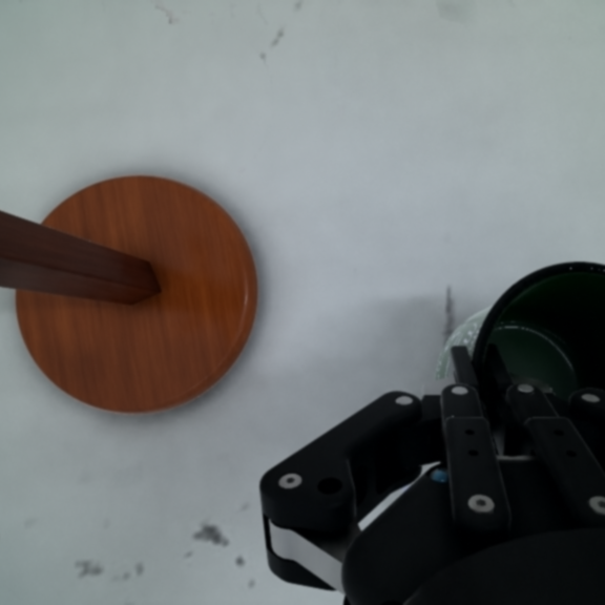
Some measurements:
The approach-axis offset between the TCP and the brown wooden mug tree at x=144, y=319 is 87 mm.
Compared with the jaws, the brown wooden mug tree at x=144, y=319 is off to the left.
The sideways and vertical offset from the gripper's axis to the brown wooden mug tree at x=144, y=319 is 183 mm left and 15 mm down.
